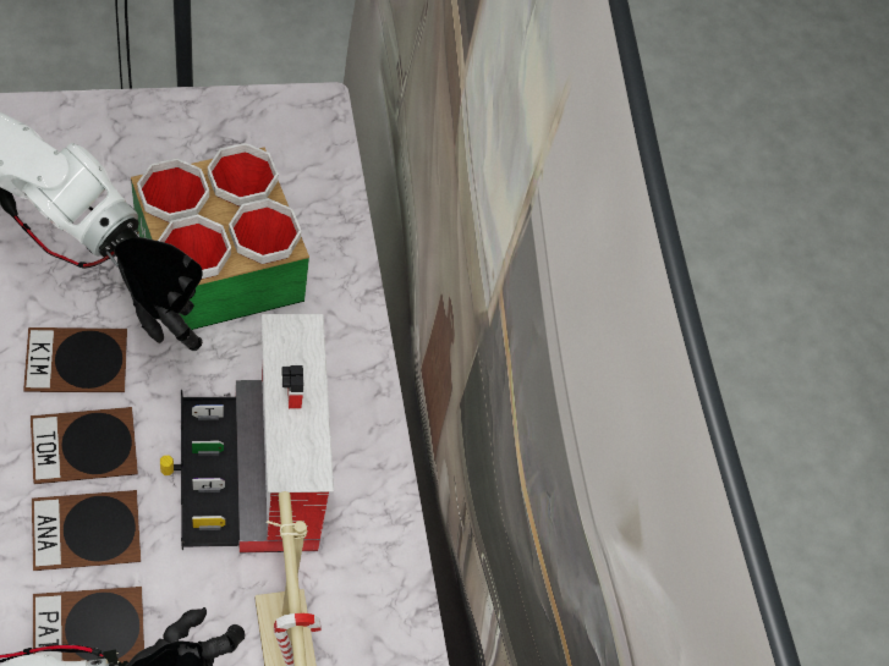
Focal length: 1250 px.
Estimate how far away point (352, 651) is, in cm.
180.7
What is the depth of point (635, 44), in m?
0.930
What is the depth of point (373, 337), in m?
2.040
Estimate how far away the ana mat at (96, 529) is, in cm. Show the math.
Actual span: about 15.7 cm
Endpoints: (31, 534), (139, 526)
Apparent span = sqrt((139 - 31)^2 + (534 - 526)^2) = 108 px
Distance = focal length * actual span / apparent span = 1250 * 15.7 / 108 = 181.7 cm
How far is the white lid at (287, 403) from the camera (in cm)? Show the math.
Actual span: about 8.9 cm
Endpoints: (264, 404), (328, 402)
Apparent span = sqrt((328 - 264)^2 + (404 - 402)^2) = 64 px
Distance = focal length * actual span / apparent span = 1250 * 8.9 / 64 = 173.8 cm
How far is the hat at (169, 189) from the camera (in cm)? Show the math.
Actual span: about 10.7 cm
Endpoints: (140, 197), (206, 180)
Apparent span = sqrt((206 - 140)^2 + (197 - 180)^2) = 68 px
Distance = focal length * actual span / apparent span = 1250 * 10.7 / 68 = 196.7 cm
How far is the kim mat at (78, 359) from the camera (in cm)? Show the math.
Actual span: about 15.6 cm
Endpoints: (25, 359), (125, 359)
Apparent span = 125 - 25 = 100 px
Distance = focal length * actual span / apparent span = 1250 * 15.6 / 100 = 195.0 cm
